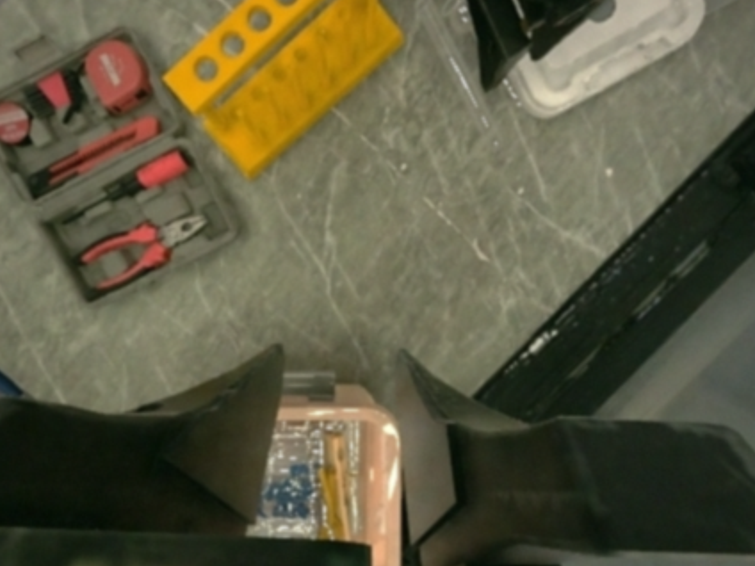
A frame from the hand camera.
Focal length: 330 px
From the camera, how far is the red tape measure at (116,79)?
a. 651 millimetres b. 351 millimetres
b.
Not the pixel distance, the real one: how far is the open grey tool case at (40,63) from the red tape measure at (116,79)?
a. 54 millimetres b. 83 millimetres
b.
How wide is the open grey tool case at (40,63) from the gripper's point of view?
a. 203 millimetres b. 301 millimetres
a.
